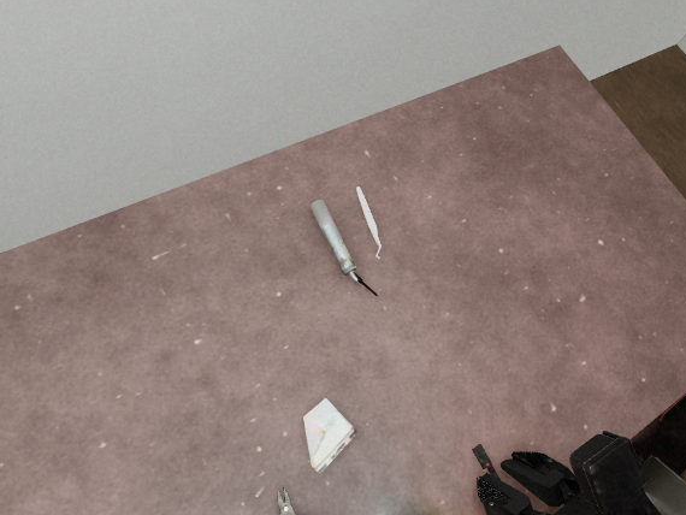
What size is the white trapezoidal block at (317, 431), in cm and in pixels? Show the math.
Actual size ≈ 5.8 cm
Opposite edges: (303, 416), (338, 453)
Size in pixels = √((338 - 303)² + (453 - 416)²) = 51 px
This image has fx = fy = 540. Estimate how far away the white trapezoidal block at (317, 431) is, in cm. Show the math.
Distance from the camera = focal length × actual size / size in pixels = 540 × 5.8 / 51 = 61.4 cm
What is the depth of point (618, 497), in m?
0.437
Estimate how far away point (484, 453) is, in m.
0.656
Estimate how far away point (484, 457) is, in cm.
65.4
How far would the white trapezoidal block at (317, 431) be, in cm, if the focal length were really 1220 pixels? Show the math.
Distance from the camera = focal length × actual size / size in pixels = 1220 × 5.8 / 51 = 138.7 cm
